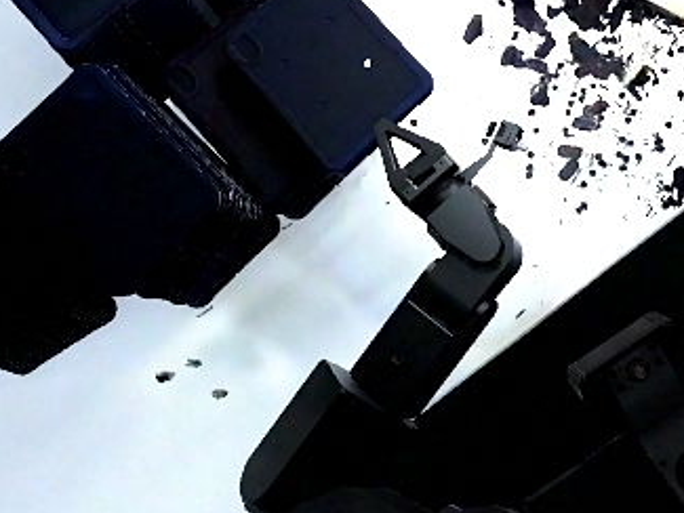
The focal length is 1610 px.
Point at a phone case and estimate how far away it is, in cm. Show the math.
Position in the image: (320, 47)
Opposite edges: (275, 112), (379, 19)
Apparent span = √((379 − 275)² + (112 − 19)²) = 140 px
Real span ≈ 14.7 cm
Depth = focal length × real span / apparent span = 1610 × 14.7 / 140 = 169.1 cm
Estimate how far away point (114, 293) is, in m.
1.549
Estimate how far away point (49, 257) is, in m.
1.638
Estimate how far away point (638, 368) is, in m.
1.263
